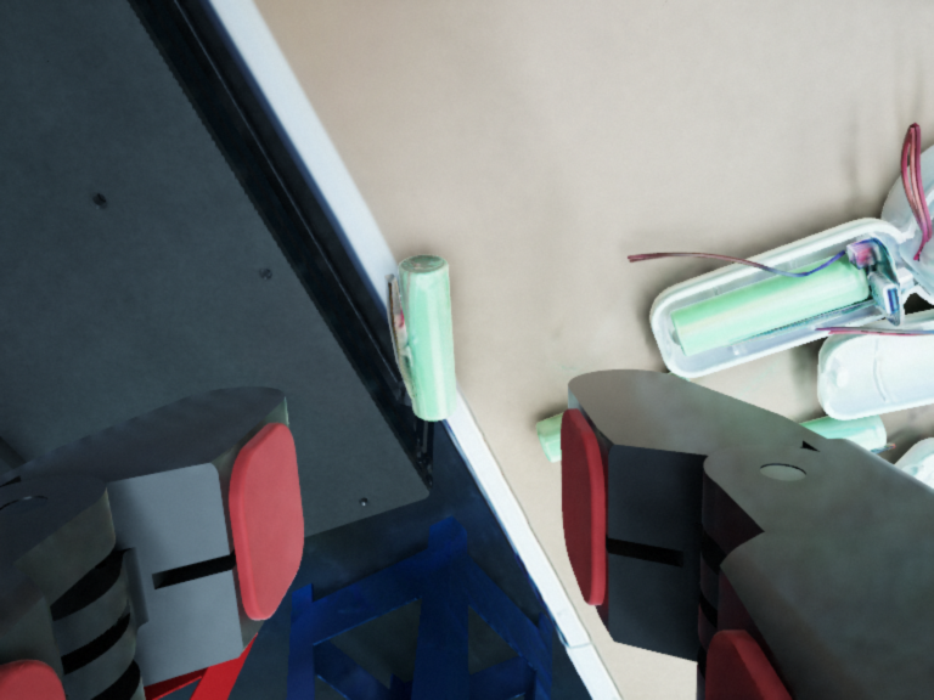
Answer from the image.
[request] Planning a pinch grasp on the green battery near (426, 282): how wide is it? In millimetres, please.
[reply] 17 millimeters.
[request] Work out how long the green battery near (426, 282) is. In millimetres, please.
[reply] 50 millimeters.
